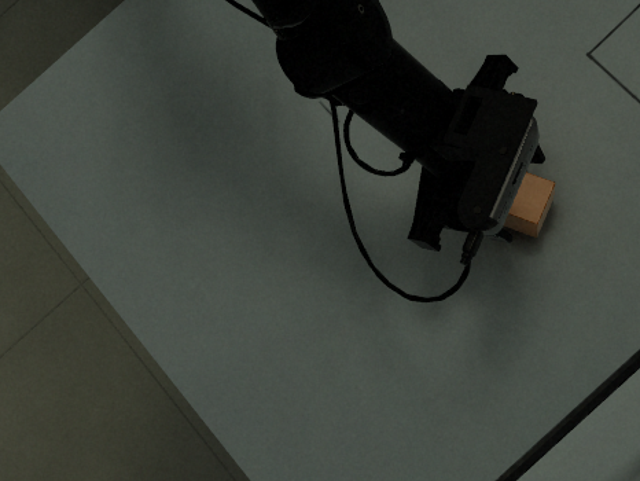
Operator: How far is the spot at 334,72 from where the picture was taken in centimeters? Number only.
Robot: 58.0
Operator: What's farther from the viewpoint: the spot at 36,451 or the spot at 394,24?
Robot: spot at 36,451
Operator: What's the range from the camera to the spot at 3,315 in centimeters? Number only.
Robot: 169.0
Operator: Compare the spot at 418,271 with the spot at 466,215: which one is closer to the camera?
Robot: spot at 466,215
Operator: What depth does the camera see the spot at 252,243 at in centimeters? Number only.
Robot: 80.3
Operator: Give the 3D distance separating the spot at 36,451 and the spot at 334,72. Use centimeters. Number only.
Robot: 125.0
